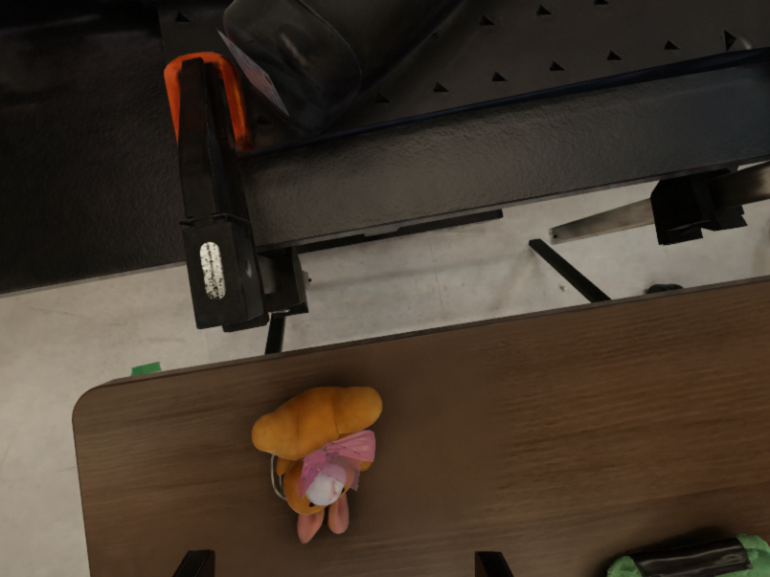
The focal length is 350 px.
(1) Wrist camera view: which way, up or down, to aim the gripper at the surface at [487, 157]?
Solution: up
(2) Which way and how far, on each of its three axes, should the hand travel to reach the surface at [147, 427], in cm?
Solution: left: 10.9, then up: 0.9, then forward: 7.2
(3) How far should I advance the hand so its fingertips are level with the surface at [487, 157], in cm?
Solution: 4.0
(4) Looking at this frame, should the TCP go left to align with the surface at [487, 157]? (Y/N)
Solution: N
